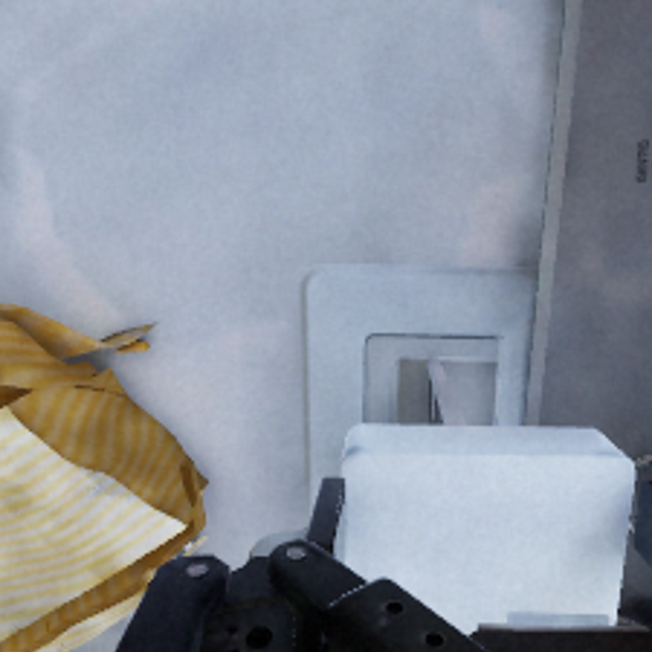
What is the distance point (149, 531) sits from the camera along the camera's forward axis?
1.005 ft

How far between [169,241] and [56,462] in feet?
0.46

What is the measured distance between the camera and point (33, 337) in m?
0.33

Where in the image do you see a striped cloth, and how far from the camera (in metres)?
(1, 494), 0.281 metres

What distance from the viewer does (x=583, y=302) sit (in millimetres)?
277

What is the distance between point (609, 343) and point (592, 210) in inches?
2.71

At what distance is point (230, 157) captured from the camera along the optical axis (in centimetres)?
33.4

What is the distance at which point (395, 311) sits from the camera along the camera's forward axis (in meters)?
0.33

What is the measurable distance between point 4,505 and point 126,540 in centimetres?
6.2

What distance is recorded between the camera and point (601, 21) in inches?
10.54

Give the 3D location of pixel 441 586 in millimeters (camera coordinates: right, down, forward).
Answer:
(36, 79, 149)

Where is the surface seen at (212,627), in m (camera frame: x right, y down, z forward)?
(-0.020, 0.058, 0.098)

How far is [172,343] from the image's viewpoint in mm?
354

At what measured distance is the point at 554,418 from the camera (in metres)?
0.30
